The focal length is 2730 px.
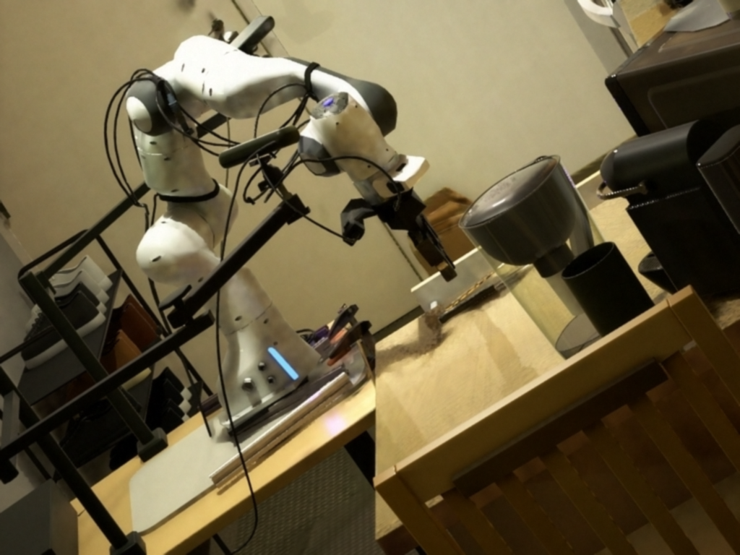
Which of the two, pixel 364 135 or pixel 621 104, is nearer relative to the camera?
pixel 621 104

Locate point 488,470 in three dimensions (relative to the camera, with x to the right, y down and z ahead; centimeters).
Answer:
(14.6, 23.7, 334.4)

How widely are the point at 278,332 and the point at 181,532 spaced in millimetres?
442

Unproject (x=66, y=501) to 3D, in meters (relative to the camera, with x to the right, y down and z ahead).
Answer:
(-0.583, 0.432, 5.252)

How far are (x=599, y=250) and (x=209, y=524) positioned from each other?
4.069ft

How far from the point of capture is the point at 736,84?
3688mm

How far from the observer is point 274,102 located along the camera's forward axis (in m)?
4.608

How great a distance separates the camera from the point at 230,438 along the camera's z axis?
16.600 ft

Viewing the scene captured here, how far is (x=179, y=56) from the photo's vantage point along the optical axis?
4.651m

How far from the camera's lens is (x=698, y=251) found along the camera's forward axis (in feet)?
12.307

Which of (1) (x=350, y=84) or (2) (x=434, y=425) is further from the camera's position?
(1) (x=350, y=84)

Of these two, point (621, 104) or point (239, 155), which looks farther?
point (239, 155)

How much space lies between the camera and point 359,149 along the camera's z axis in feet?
14.358

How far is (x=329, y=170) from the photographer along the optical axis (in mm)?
4437

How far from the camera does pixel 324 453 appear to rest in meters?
4.721

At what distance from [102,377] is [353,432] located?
75.9cm

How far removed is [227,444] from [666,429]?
179.4 centimetres
